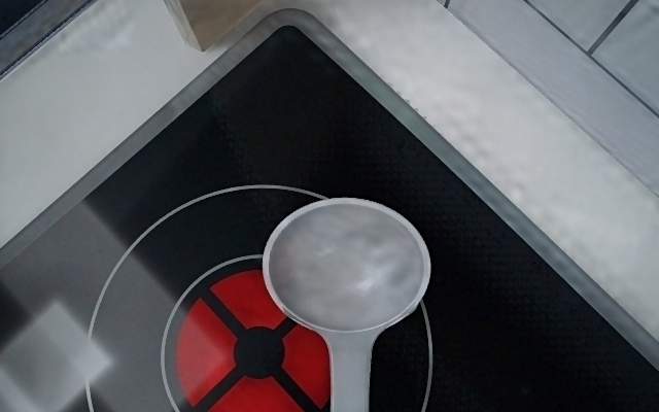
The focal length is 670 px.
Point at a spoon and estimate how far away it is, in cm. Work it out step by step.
Location: (347, 265)
Opposite edges: (302, 326), (430, 259)
Apparent size = √((430 − 302)² + (326 − 259)²) = 144 px
Physical size ≈ 3.4 cm
Distance from the camera = focal length × physical size / apparent size = 670 × 3.4 / 144 = 15.8 cm
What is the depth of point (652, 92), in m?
0.184
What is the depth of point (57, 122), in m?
0.230
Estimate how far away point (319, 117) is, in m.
0.224
